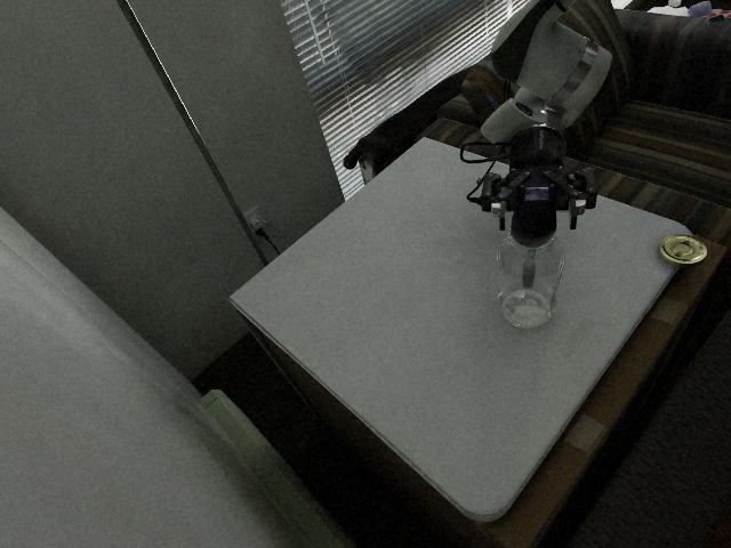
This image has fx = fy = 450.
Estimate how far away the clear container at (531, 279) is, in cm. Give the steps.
Actual size ≈ 8.1 cm
Endpoints: (499, 277), (559, 281)
Size in the image = sqrt((559 - 499)^2 + (281 - 277)^2) = 60 px
Distance = focal length * actual size / size in the image = 450 * 8.1 / 60 = 60.8 cm
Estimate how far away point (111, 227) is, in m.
1.065
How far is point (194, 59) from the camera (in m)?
1.028
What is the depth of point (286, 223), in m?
1.433
